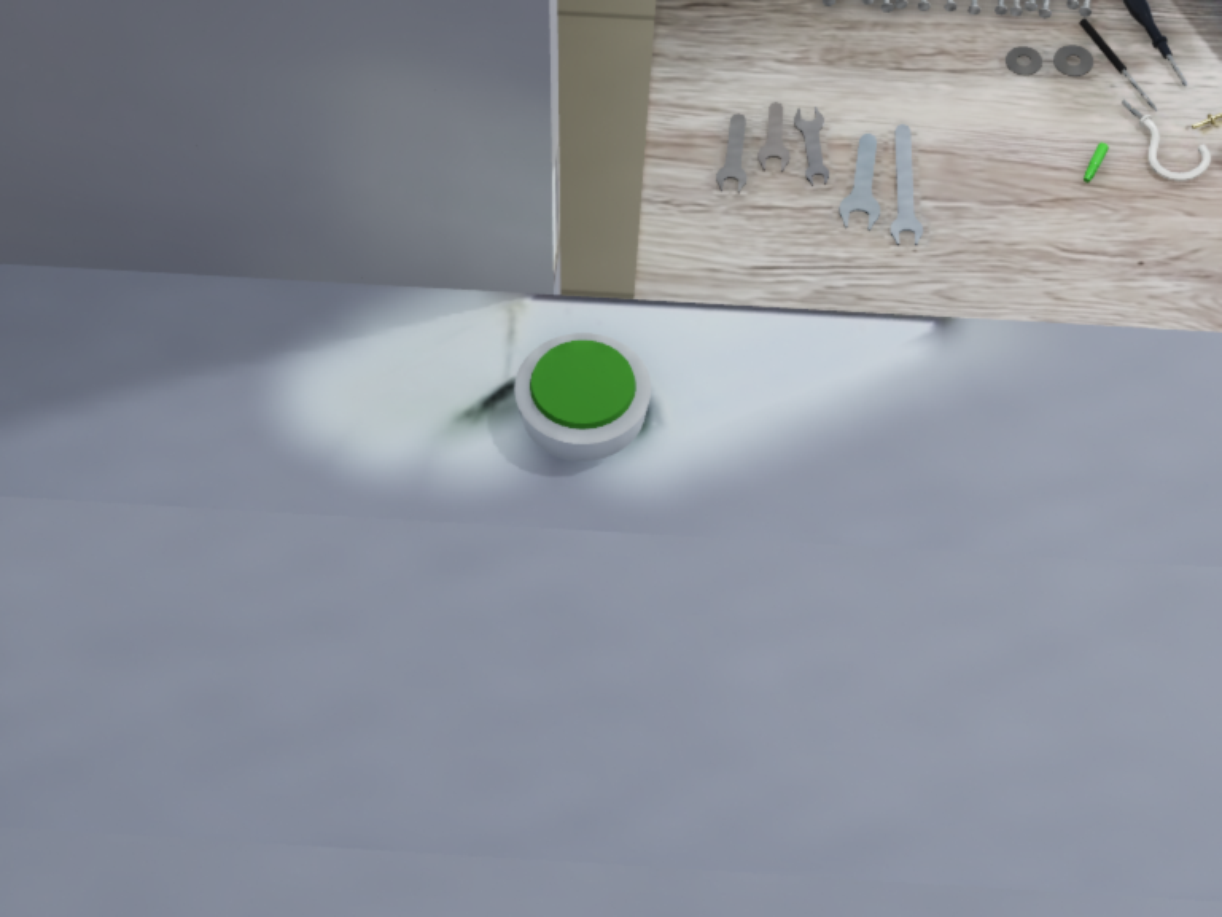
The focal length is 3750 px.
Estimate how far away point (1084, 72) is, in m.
2.228
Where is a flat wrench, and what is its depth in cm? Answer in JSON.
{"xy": [864, 180], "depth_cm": 218.1}
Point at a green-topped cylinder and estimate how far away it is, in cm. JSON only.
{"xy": [607, 381], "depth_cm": 197.0}
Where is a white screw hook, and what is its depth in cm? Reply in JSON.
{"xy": [1160, 172], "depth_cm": 218.3}
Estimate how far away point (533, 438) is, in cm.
197.7
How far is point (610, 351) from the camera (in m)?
1.982
